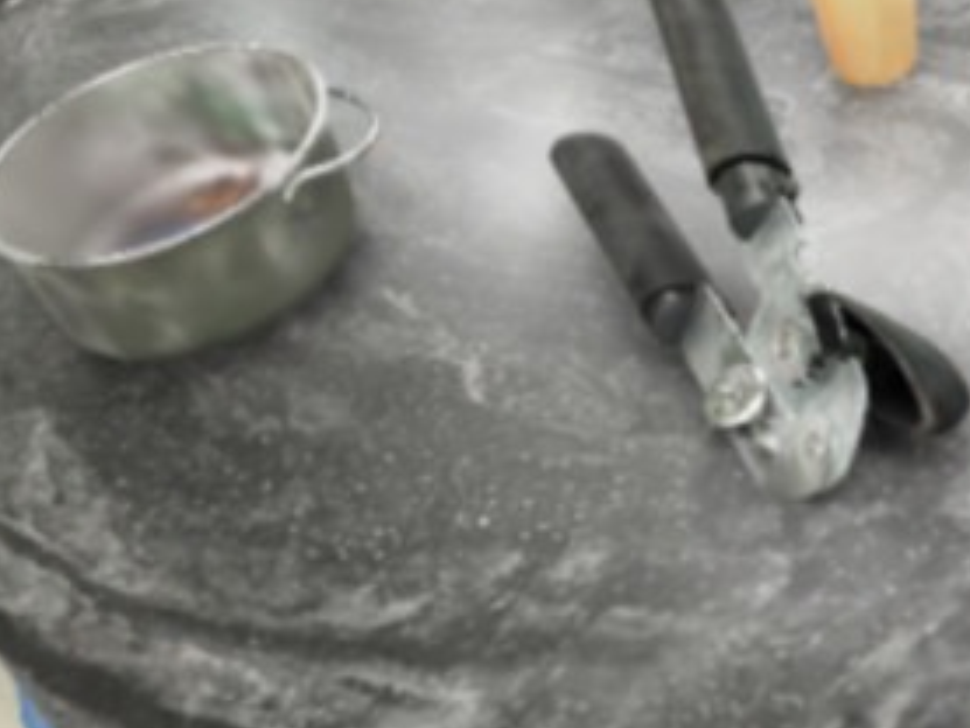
What's the range from the camera to the small silver metal pot seen at column 117, row 239? approx. 63.3 cm
For a two-finger grasp, how wide is the small silver metal pot seen at column 117, row 239? approx. 12.2 cm
In this picture, how far from the camera is the can opener? approx. 46.7 cm
